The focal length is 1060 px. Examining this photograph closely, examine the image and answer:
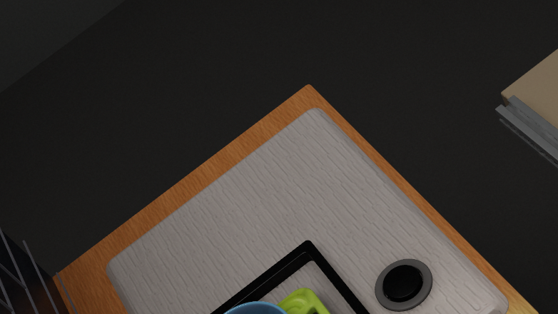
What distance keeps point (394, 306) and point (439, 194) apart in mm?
1052

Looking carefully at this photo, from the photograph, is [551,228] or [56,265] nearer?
[551,228]

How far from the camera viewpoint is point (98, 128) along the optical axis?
231.7 cm

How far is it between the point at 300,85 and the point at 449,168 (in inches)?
16.71

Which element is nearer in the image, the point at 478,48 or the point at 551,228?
the point at 551,228

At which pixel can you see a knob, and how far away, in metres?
(398,280), 0.772 metres

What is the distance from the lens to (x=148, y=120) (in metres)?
2.259

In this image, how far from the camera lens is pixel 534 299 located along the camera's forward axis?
5.229 ft

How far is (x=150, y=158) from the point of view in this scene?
2.178 m

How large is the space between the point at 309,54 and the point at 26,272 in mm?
1360

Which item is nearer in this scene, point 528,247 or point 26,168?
point 528,247

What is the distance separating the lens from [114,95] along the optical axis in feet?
7.764

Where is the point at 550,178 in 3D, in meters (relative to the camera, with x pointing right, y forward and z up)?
(0.443, 1.721, -0.034)

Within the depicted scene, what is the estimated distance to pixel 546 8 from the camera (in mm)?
1964

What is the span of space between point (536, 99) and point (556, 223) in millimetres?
844

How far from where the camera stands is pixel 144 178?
7.050 ft

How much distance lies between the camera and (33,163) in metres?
2.339

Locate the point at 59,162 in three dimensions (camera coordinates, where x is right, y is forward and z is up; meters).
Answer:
(-0.477, 2.300, -0.012)
